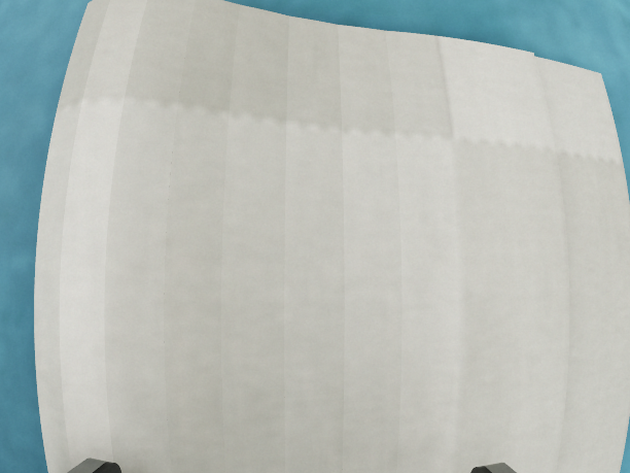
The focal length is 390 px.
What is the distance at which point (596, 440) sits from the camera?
12.1 centimetres

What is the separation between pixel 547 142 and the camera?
5.37 inches

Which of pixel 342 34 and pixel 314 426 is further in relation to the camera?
pixel 342 34

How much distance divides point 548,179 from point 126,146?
0.150m

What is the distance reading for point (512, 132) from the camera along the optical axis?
13.6cm

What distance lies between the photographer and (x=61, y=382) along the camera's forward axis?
8.6 centimetres

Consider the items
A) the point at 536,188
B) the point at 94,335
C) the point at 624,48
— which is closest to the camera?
the point at 94,335

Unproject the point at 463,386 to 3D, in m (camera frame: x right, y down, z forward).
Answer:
(0.052, 0.052, 0.122)

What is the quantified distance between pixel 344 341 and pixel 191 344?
0.157ft

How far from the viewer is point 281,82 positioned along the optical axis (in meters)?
0.127

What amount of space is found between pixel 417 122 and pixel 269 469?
5.11 inches

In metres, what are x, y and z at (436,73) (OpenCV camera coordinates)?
(0.048, -0.064, 0.139)

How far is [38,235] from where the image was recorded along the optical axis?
9.6 centimetres

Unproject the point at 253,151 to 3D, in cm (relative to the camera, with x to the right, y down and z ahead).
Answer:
(-1.9, -2.7, 12.0)

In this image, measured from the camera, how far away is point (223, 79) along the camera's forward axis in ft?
0.388

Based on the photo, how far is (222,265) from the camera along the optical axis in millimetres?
111

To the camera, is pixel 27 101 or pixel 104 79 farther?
pixel 27 101

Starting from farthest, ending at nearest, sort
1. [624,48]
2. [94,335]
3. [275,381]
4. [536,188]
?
[624,48] > [536,188] > [275,381] > [94,335]

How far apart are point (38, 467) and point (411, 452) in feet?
0.504

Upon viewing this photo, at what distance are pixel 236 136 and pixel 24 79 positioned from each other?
126 millimetres

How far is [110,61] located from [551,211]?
0.165 meters

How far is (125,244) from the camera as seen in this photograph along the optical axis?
9.8 cm

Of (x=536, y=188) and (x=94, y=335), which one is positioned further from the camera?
(x=536, y=188)
